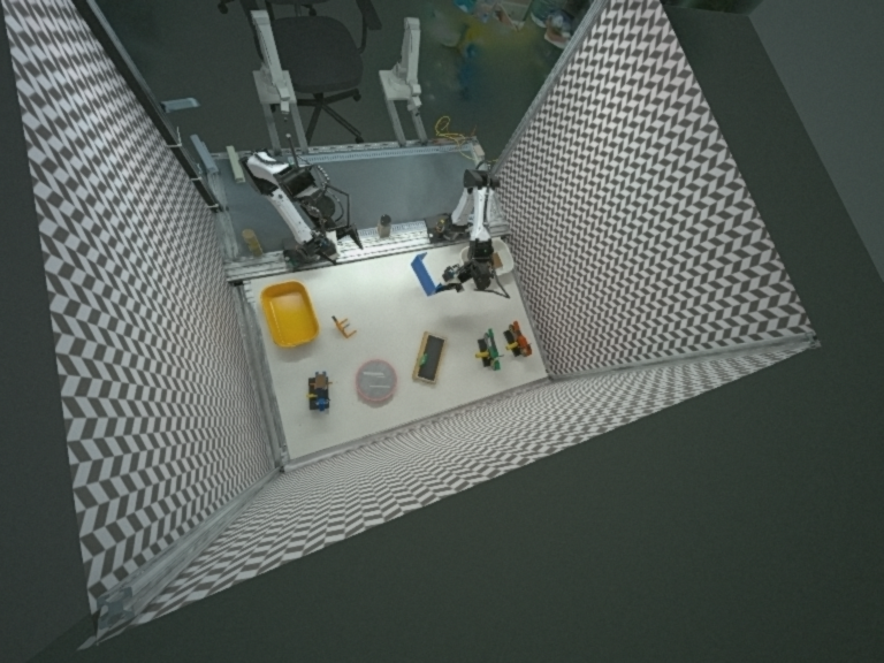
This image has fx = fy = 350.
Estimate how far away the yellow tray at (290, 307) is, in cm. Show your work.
Actual span ≈ 24.7 cm
Opposite edges: (280, 282), (299, 344)
Span in the image = √((299 - 280)² + (344 - 282)²) = 65 px
Depth = focal length × actual span / span in the image = 350 × 24.7 / 65 = 133.0 cm
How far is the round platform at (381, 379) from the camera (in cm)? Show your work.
Actual span ≈ 15.7 cm
Opposite edges: (355, 379), (397, 379)
Span in the image = 397 - 355 = 42 px
Depth = focal length × actual span / span in the image = 350 × 15.7 / 42 = 130.8 cm
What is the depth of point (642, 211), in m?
1.034
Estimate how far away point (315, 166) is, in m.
0.958
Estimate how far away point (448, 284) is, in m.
1.322
